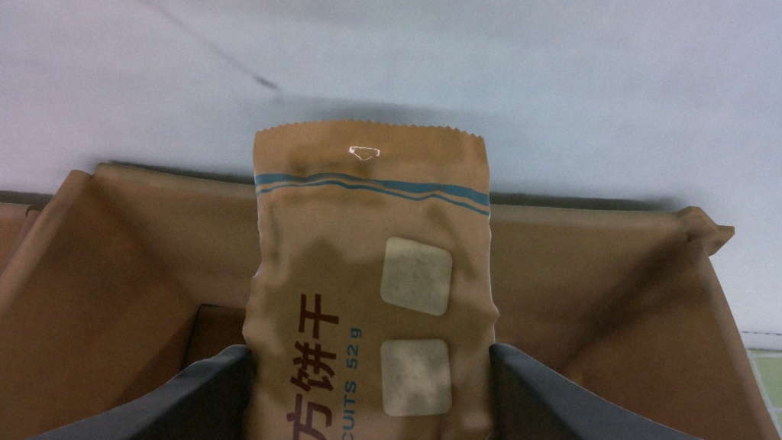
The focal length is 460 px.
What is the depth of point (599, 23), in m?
0.13
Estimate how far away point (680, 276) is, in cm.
19.4
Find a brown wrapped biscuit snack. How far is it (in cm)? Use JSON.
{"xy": [353, 274], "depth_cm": 10.0}
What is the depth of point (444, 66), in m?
0.14
